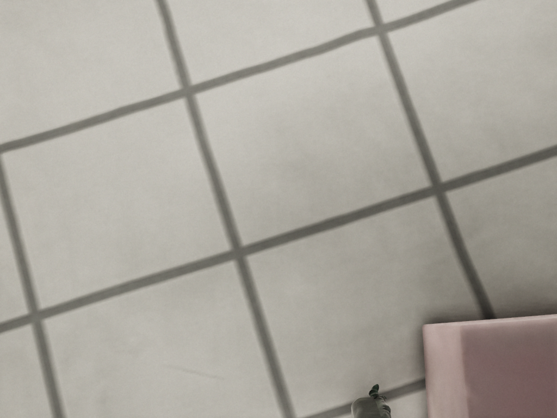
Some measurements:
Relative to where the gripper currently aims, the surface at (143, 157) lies 80 mm to the left and 39 mm up.
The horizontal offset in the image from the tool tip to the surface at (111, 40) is 89 mm to the left.
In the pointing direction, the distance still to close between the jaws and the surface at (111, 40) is 61 mm.
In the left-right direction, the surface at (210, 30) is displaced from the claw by 65 mm to the left.
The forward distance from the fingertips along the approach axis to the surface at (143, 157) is 49 mm.
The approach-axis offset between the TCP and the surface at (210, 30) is 61 mm.
